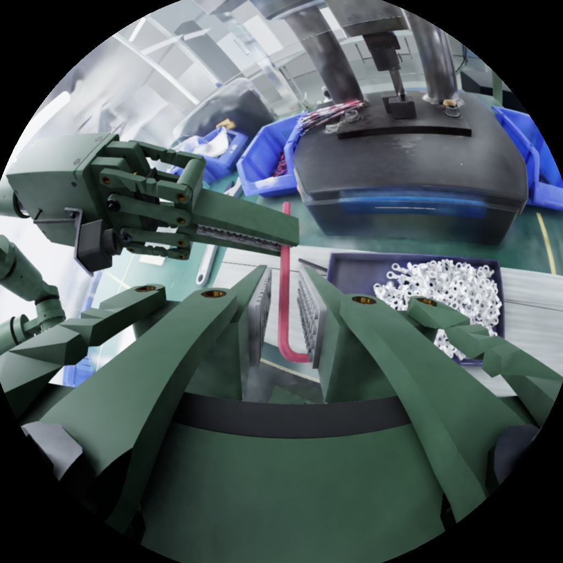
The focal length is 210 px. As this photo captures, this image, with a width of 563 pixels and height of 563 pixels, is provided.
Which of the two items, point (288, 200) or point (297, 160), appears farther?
point (288, 200)

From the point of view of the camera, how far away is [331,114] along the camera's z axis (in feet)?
0.837

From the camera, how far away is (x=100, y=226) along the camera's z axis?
0.085 meters

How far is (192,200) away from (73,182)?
7.6 cm

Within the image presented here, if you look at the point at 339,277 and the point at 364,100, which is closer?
the point at 339,277

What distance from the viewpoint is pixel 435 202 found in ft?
0.499

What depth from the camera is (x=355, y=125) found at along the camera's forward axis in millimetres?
219

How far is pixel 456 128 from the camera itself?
135mm

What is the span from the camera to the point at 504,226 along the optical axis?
0.397 feet

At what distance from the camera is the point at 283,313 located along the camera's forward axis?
0.399ft

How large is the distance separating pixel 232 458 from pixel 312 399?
2.596 ft

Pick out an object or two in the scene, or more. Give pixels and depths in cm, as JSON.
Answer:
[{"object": "black plate", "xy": [403, 120], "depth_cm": 17.9}, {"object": "red hex key", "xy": [281, 342], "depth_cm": 11.4}, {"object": "press machine", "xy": [425, 171], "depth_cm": 15.4}]

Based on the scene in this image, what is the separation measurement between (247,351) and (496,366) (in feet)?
0.195

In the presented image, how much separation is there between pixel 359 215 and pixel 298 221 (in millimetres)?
113

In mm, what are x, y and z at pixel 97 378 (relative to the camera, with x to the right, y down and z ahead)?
(-19, 10, 14)

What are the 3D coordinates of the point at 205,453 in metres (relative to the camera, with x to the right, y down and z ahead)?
(-0.007, 0.016, 0.013)

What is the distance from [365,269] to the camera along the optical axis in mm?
203

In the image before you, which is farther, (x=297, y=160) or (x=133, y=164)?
(x=297, y=160)
